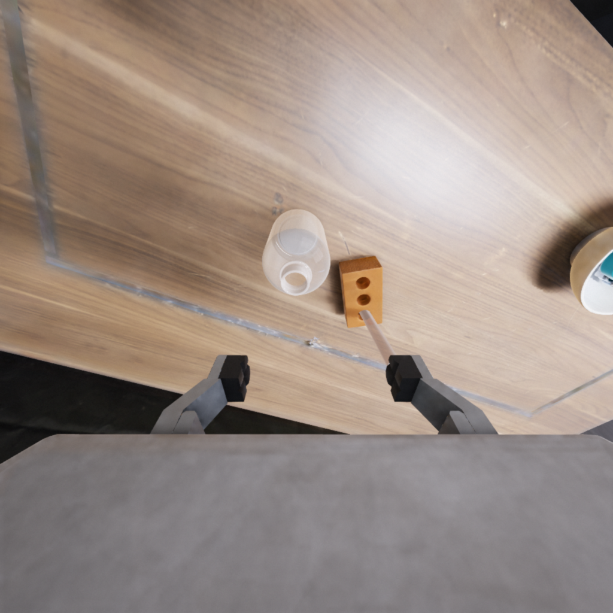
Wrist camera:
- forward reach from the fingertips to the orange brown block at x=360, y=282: 8.5 in
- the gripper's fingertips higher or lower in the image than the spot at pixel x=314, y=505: higher
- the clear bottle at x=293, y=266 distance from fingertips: 4.3 in
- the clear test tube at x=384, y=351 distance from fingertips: 6.5 in
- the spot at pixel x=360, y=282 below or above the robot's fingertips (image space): above
